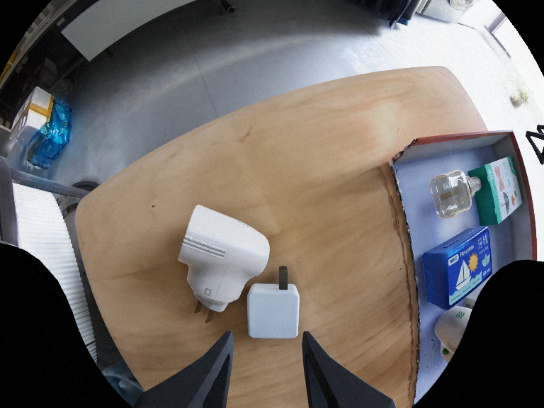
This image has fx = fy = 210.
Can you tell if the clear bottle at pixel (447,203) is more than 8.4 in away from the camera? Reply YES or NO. NO
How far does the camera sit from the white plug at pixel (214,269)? About 4.5 in
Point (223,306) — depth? About 5.0 in
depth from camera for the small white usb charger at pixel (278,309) About 5.1 in
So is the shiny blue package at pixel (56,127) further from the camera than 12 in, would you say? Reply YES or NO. YES
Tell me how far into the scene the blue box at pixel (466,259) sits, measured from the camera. About 4.8 in
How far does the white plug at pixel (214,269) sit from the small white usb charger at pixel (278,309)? About 2.1 in
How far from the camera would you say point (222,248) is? About 4.4 in
